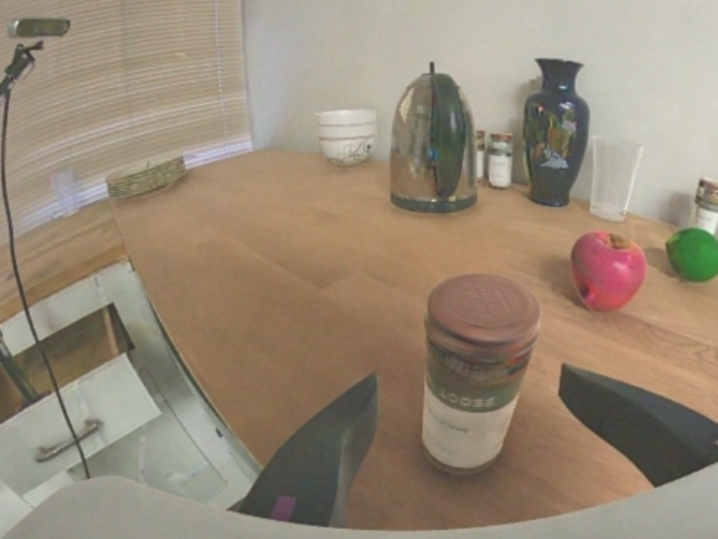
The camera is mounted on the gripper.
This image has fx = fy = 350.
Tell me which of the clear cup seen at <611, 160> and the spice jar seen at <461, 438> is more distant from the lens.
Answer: the clear cup
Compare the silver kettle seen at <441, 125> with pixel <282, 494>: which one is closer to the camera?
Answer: pixel <282, 494>
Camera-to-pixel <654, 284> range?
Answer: 298 mm
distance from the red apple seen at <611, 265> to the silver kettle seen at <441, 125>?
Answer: 273 mm
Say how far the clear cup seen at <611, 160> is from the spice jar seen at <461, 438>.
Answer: 500 mm
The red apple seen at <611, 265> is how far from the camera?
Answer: 233 mm
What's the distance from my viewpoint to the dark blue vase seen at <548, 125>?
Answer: 455 mm
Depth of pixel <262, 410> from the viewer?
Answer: 226 mm
